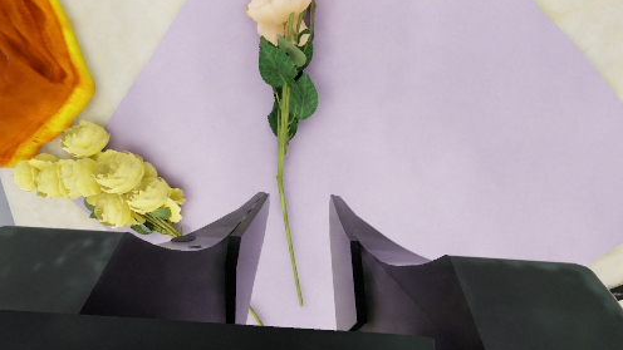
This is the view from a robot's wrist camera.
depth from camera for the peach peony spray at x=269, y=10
The depth is 22.4 centimetres.
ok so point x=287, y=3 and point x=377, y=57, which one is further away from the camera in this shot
point x=377, y=57
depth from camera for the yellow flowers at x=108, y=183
I'd say 28.3 centimetres.
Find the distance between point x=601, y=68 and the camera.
Around 25.5 centimetres.
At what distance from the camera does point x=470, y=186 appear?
Depth: 28.9 centimetres.
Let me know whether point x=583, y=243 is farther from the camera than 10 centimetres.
yes
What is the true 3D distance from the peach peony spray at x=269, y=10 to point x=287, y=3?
That's roughly 1.7 centimetres.
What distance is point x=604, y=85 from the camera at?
25.5 centimetres or so.
